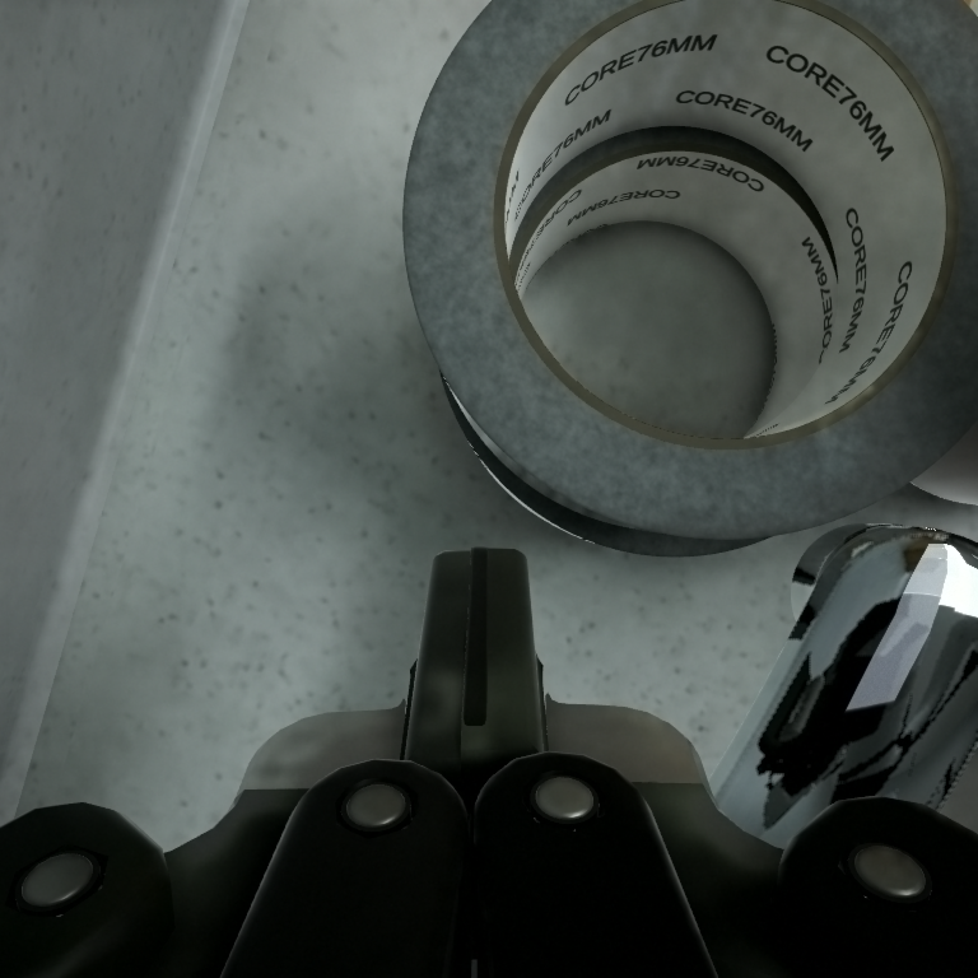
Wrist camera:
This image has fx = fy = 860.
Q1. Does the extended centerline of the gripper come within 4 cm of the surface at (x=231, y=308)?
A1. no

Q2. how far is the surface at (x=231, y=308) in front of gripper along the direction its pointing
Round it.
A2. 16 cm

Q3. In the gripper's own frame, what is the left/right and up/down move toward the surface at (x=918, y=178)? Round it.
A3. 8 cm to the right, then 5 cm up

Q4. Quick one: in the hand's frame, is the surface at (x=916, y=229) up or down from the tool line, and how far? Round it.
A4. 4 cm up

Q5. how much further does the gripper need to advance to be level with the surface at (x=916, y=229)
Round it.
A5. 8 cm

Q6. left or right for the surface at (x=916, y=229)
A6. right

